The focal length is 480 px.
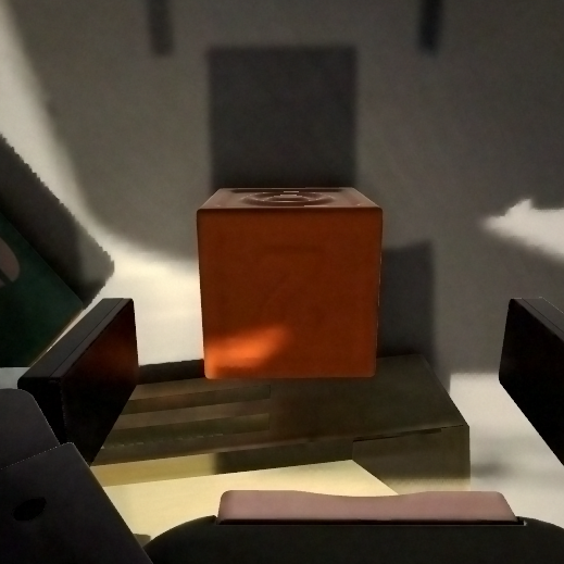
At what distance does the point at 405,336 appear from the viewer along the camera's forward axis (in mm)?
203

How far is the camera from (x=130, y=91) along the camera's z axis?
17.3 cm

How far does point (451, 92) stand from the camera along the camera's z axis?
0.174m

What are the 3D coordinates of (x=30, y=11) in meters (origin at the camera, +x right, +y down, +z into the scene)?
(-0.088, -0.095, 0.164)

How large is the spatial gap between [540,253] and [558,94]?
61 mm

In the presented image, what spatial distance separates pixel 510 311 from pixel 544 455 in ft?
0.505

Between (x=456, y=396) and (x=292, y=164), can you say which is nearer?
(x=292, y=164)

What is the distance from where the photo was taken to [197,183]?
18.3 cm

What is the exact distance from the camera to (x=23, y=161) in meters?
0.180

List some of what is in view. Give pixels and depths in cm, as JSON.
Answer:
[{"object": "red-orange block", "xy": [322, 251], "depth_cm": 13.7}]

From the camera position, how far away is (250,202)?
0.490ft

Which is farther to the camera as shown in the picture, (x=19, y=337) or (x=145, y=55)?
(x=145, y=55)

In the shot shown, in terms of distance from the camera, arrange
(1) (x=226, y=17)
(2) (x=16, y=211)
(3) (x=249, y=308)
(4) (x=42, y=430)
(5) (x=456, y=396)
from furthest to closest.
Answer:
(5) (x=456, y=396) > (2) (x=16, y=211) > (1) (x=226, y=17) > (3) (x=249, y=308) > (4) (x=42, y=430)

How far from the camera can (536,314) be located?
97 mm

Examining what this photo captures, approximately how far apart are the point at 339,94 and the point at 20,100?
4.64 inches

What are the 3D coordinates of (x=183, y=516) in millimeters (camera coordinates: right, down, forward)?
(-46, 109, 225)

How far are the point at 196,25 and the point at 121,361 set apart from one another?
0.127m

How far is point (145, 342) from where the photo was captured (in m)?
0.203
